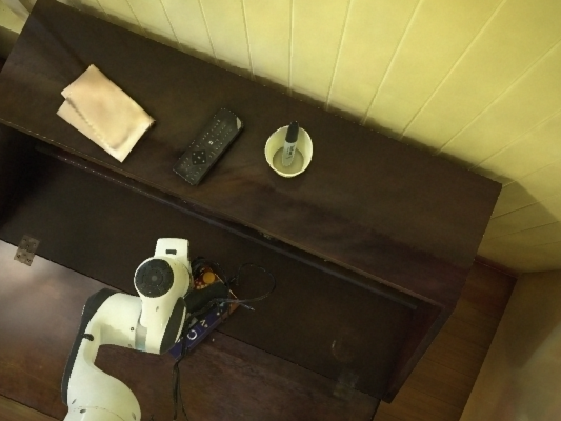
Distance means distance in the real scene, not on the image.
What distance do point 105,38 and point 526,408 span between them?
144.2 cm

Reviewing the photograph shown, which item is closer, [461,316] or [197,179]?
[197,179]

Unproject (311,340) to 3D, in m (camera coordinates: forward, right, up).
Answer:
(1.501, 0.070, -0.299)

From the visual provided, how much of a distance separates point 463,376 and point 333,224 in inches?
50.13

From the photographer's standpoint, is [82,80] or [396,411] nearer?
[82,80]

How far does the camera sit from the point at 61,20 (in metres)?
1.33

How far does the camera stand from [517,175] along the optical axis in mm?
1280

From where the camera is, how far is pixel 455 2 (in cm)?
76.2

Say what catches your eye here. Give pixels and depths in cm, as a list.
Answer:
- cream folded sheet (107, 112): 129.3 cm
- black remote control (195, 165): 126.4 cm

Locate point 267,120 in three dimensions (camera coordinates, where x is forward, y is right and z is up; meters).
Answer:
(1.302, -0.025, 0.179)

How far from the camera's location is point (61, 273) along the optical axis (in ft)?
5.00

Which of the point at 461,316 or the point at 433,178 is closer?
the point at 433,178

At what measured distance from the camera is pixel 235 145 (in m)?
1.30

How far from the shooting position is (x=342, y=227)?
1276 mm

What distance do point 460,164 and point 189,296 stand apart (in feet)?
2.06

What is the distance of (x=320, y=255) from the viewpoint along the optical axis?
127.3 cm

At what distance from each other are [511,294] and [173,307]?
1.52 m

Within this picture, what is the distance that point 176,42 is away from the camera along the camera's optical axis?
1.37 metres
